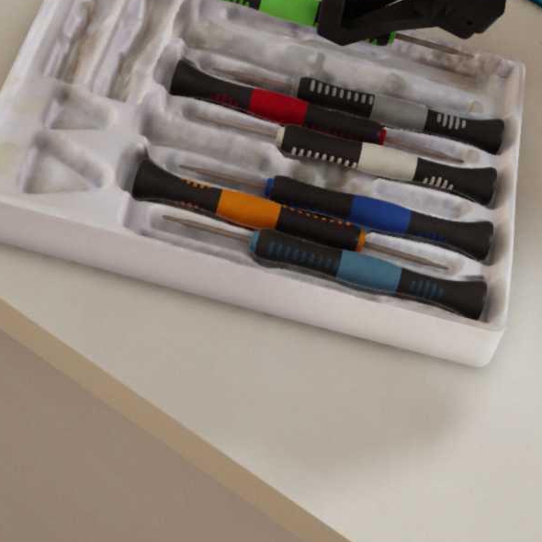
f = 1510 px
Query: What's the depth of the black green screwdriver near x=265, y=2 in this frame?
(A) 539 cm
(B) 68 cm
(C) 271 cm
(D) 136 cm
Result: B
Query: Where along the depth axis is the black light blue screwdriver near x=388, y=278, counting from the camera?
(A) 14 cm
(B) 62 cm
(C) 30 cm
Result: B
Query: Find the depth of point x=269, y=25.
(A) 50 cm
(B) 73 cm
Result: B
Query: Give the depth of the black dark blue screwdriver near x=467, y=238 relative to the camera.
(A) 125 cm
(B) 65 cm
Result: B
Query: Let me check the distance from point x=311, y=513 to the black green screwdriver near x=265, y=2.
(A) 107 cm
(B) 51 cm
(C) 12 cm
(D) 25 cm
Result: D
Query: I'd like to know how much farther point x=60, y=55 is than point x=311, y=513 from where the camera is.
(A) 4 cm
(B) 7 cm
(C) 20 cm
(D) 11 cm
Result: D
